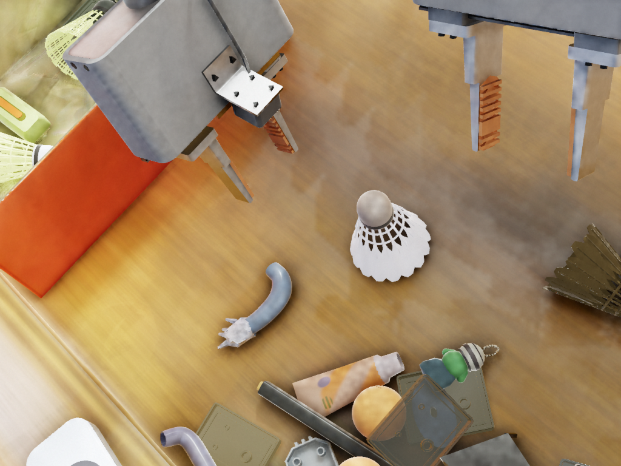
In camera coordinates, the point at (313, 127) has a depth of 822 millimeters.
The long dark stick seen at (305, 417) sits 696 millimeters from the camera.
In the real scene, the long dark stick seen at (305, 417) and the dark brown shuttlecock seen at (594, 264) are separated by 230 millimeters, point to point.
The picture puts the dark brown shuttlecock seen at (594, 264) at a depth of 656 millimeters.
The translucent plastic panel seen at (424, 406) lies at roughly 663 millimeters from the camera.
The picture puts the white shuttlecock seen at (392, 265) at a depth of 728 millimeters.
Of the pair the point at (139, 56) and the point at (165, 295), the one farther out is the point at (165, 295).
